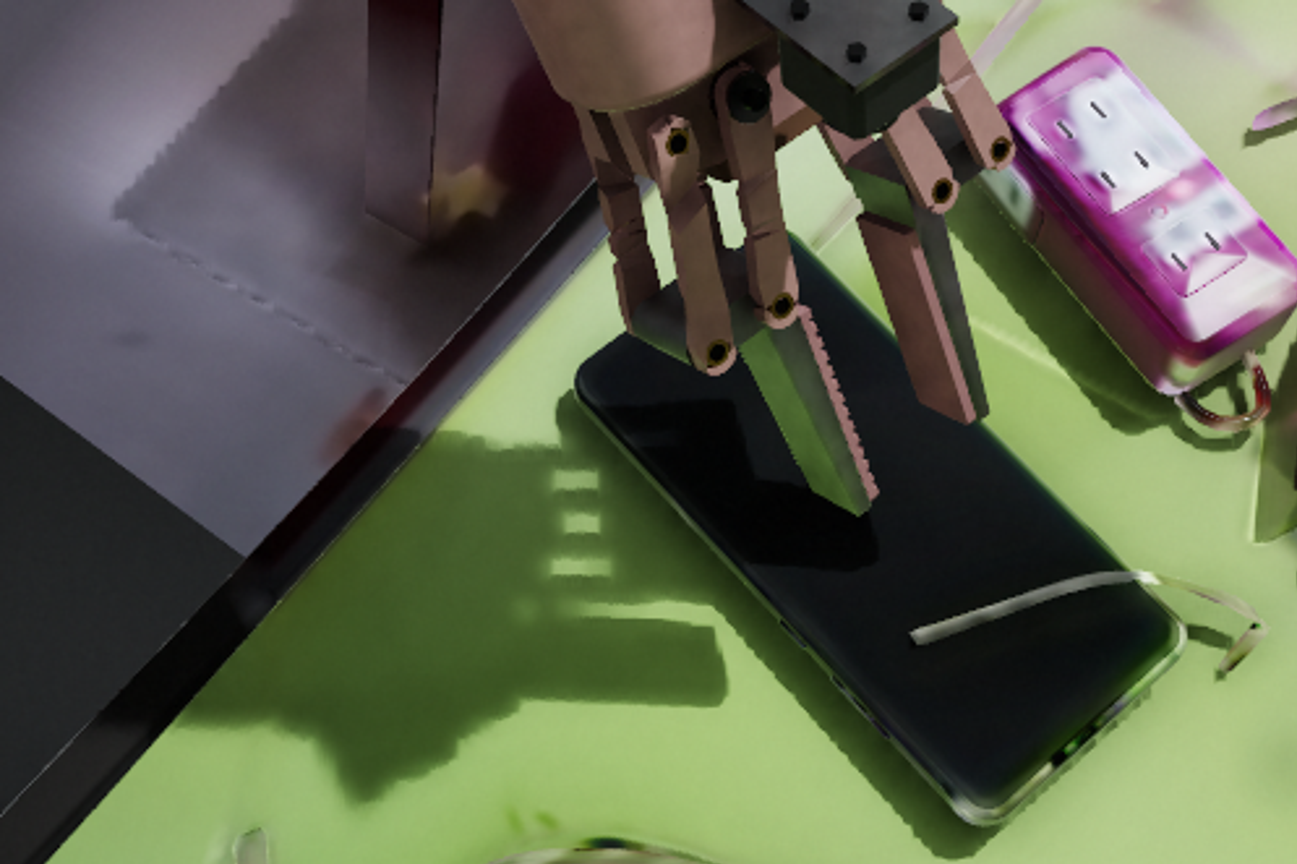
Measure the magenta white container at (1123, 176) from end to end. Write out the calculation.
Physical size: about 10.7 cm
Edges: (1018, 89), (1262, 365)
Size in pixels = sqrt((1262 - 1018)^2 + (365 - 89)^2) = 368 px
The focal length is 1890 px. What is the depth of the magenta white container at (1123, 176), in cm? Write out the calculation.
Depth = focal length * physical size / size in pixels = 1890 * 10.7 / 368 = 55.0 cm
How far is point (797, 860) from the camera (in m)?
0.481
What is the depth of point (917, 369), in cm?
46.8
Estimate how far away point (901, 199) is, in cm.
42.9
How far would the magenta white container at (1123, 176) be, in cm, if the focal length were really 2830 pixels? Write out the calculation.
Depth = focal length * physical size / size in pixels = 2830 * 10.7 / 368 = 82.3 cm
